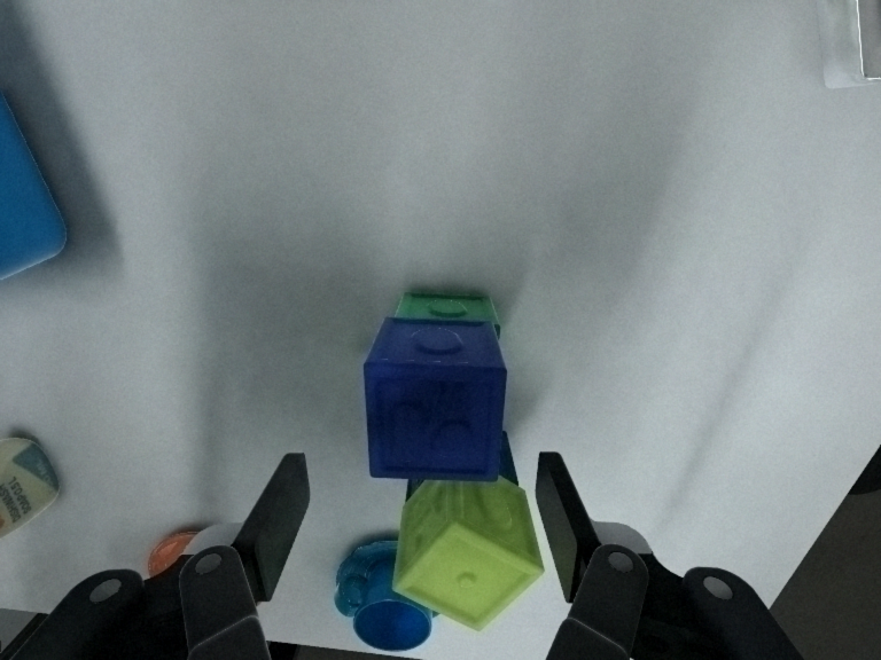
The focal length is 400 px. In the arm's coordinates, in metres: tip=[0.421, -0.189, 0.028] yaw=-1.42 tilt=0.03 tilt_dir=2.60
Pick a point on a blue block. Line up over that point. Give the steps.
Blue block: pixel (439, 410)
Going straight down, the gripper lands at: (426, 431)
Gap right in the picture ≈ 0.004 m
Gap up in the picture ≈ 0.009 m
Picture right, in the arm's axes = (cos(yaw), sin(yaw)) = (cos(-1.42), sin(-1.42)) = (0.150, -0.989)
Picture up, in the arm's axes = (-sin(yaw), cos(yaw)) = (0.989, 0.150)
Move = gap right · picture right + gap up · picture up = 0.004 · (0.150, -0.989) + 0.009 · (0.989, 0.150) = (0.010, -0.003) m
New position = tip + move = (0.421, -0.189) + (0.010, -0.003) = (0.431, -0.192) m
Distance to move = √(0.010² + (-0.003)²) = 0.010 m
Lined up before moving (within 0.02 m)? 0.010 < 0.02, so yes
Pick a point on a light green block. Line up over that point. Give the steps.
Light green block: pixel (490, 526)
Going straight down, the gripper lands at: (426, 431)
Gap right in the picture ≈ 0.029 m
Gap up in the picture ≈ -0.063 m
Picture right, in the arm's axes = (cos(yaw), sin(yaw)) = (cos(-1.42), sin(-1.42)) = (0.150, -0.989)
Picture up, in the arm's axes = (-sin(yaw), cos(yaw)) = (0.989, 0.150)
Move = gap right · picture right + gap up · picture up = 0.029 · (0.150, -0.989) + (-0.063) · (0.989, 0.150) = (-0.058, -0.038) m
New position = tip + move = (0.421, -0.189) + (-0.058, -0.038) = (0.363, -0.227) m
Distance to move = √((-0.058)² + (-0.038)²) = 0.069 m
Lined up before moving (within 0.02 m)? 0.069 ≥ 0.02, so no
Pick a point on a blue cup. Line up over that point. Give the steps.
Blue cup: pixel (389, 613)
Going straight down, the gripper lands at: (426, 431)
Gap right in the picture ≈ -0.038 m
Gap up in the picture ≈ -0.241 m
Picture right, in the arm's axes = (cos(yaw), sin(yaw)) = (cos(-1.42), sin(-1.42)) = (0.150, -0.989)
Picture up, in the arm's axes = (-sin(yaw), cos(yaw)) = (0.989, 0.150)
Move = gap right · picture right + gap up · picture up = -0.038 · (0.150, -0.989) + (-0.241) · (0.989, 0.150) = (-0.244, 0.001) m
New position = tip + move = (0.421, -0.189) + (-0.244, 0.001) = (0.177, -0.188) m
Distance to move = √((-0.244)² + 0.001²) = 0.244 m
Lined up before moving (within 0.02 m)? 0.244 ≥ 0.02, so no
